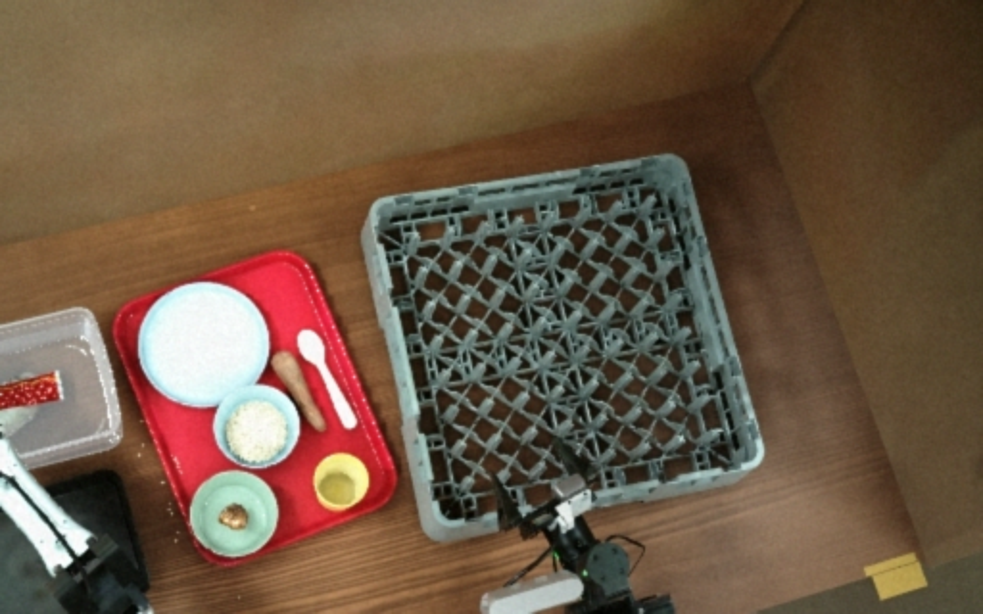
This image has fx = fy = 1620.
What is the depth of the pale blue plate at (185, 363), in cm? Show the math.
Physical size ≈ 18.3 cm
Opposite edges: (147, 375), (257, 311)
Size in the image = √((257 - 147)² + (375 - 311)²) = 127 px
Depth = focal length × physical size / size in the image = 1620 × 18.3 / 127 = 233.4 cm
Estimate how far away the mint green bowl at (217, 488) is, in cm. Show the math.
Physical size ≈ 11.8 cm
Opposite edges: (195, 533), (272, 494)
Size in the image = √((272 - 195)² + (533 - 494)²) = 86 px
Depth = focal length × physical size / size in the image = 1620 × 11.8 / 86 = 222.3 cm
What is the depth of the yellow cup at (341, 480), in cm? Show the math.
Physical size ≈ 8.2 cm
Opposite edges: (341, 452), (341, 509)
Size in the image = 509 - 452 = 57 px
Depth = focal length × physical size / size in the image = 1620 × 8.2 / 57 = 233.1 cm
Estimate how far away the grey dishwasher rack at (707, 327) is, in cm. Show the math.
Physical size ≈ 52.0 cm
Opposite edges: (393, 375), (723, 306)
Size in the image = √((723 - 393)² + (375 - 306)²) = 337 px
Depth = focal length × physical size / size in the image = 1620 × 52.0 / 337 = 250.0 cm
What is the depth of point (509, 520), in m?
2.104
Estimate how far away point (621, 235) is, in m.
2.511
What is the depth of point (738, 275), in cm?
252.4
